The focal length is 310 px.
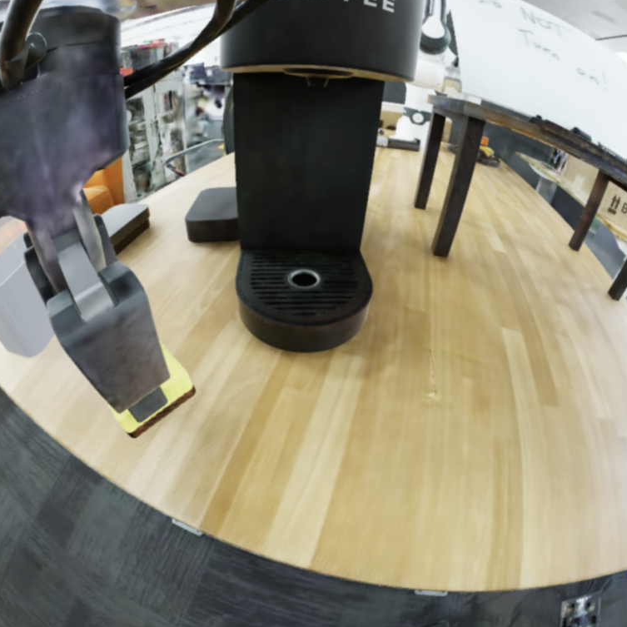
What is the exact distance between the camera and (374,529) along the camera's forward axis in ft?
0.475

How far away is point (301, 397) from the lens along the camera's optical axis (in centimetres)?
21.2

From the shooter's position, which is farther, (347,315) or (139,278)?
(139,278)

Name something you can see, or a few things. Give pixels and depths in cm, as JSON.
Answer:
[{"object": "small stand", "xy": [464, 161], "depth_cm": 28.3}, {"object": "slotted drip tray", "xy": [259, 285], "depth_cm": 25.4}, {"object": "black stand", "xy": [600, 153], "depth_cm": 20.9}]

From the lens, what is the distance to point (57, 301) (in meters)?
0.063

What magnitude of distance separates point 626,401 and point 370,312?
0.315 meters

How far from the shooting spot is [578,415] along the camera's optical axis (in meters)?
0.198

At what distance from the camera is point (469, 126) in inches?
10.08

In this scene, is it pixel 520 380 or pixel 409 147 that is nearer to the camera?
pixel 520 380

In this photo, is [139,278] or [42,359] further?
[139,278]

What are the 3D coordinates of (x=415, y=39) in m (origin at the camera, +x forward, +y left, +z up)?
(0.112, -0.054, 0.146)

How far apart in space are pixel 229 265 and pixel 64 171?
0.266 meters

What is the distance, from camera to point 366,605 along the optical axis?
21.47 inches

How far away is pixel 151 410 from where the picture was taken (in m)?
0.146

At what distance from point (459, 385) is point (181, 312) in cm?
24.9

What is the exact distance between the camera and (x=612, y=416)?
19.2 cm

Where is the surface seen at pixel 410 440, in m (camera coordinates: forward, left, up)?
(0.189, -0.065, -0.086)

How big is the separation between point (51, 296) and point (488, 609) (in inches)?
44.09
